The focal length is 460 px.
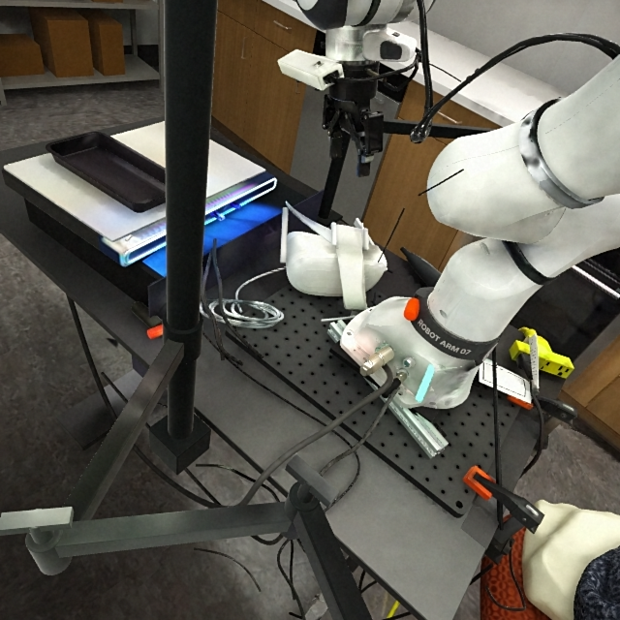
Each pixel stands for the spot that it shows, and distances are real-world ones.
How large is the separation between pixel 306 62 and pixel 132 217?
358mm

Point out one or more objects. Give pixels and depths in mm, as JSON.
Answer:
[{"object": "black tray", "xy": [129, 166], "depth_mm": 851}, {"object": "flat rectangular panel", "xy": [93, 205], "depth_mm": 746}, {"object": "white vr headset", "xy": [319, 271], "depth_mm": 829}]

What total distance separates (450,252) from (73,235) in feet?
4.93

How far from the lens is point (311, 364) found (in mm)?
755

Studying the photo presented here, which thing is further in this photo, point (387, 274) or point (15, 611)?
point (15, 611)

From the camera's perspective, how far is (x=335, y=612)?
302mm

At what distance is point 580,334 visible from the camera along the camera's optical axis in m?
1.62

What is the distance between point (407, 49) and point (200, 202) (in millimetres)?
435

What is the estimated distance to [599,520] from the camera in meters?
0.88

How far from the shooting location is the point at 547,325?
1695mm

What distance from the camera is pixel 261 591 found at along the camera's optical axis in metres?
1.19

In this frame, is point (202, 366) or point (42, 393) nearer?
point (202, 366)

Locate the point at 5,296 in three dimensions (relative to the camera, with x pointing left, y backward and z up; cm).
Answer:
(112.3, -170.5, 4.8)

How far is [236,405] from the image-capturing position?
68.6 centimetres

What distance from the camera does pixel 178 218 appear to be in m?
0.38

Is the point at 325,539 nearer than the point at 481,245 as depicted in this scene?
Yes

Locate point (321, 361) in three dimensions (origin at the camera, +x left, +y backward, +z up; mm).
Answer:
(-18, -764, -86)

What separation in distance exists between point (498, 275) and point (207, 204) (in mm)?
508
